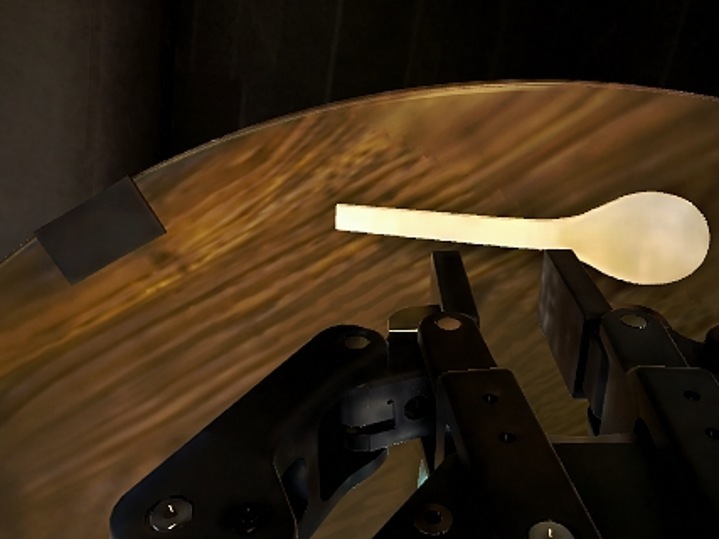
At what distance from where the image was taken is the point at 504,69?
1234 millimetres

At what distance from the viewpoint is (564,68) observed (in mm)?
1225

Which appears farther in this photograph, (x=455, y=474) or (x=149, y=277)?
(x=149, y=277)

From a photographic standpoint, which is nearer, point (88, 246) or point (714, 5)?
point (88, 246)

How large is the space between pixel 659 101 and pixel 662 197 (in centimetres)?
3.6

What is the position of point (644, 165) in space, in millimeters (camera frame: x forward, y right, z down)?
(253, 112, -41)

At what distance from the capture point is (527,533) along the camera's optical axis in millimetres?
74

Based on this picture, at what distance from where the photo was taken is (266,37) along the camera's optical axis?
124.6 centimetres

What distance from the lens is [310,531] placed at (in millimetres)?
112

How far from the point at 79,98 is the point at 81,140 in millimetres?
60

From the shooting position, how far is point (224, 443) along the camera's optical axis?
95mm

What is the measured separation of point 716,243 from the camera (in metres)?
0.261

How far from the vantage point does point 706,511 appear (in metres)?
0.076

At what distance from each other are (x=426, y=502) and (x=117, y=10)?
104.5cm

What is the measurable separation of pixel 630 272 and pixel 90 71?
88.6 centimetres

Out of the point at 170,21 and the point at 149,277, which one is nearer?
the point at 149,277

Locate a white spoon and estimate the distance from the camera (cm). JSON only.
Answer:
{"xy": [649, 219], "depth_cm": 25.7}

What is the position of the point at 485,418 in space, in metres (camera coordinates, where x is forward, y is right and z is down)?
(0.092, 0.018, 0.021)
